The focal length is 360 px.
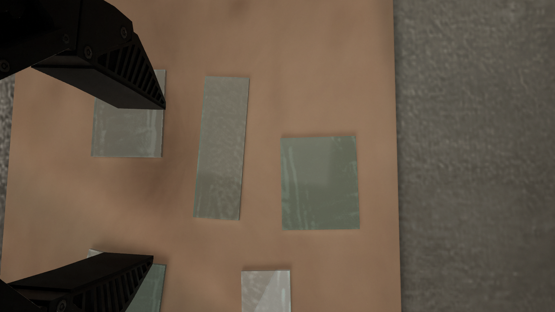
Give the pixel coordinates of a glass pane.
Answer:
[322, 187]

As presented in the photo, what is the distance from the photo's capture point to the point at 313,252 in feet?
0.672

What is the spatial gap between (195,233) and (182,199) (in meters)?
0.021

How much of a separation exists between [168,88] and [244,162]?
6.7 centimetres

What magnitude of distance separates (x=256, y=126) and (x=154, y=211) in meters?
0.080

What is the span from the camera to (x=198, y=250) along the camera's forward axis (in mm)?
210

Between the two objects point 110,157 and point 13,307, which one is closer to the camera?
point 13,307

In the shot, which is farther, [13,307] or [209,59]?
[209,59]

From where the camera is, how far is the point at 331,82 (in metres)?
0.214

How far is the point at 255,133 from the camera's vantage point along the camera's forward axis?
0.215m

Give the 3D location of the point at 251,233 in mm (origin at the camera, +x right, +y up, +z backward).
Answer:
(-15, -45, -209)

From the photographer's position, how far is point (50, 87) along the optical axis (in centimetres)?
22.8

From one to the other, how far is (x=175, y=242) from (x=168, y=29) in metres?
0.133

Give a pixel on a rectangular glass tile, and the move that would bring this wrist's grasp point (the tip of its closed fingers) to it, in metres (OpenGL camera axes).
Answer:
(214, 179), offset (0.038, 0.000, -0.010)

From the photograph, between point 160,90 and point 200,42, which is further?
point 200,42

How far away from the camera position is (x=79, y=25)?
4.77 inches

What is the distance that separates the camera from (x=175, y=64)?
22.3cm

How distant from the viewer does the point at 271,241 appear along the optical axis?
207 millimetres

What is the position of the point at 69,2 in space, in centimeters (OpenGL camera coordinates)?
(-6.7, 5.0, -11.5)
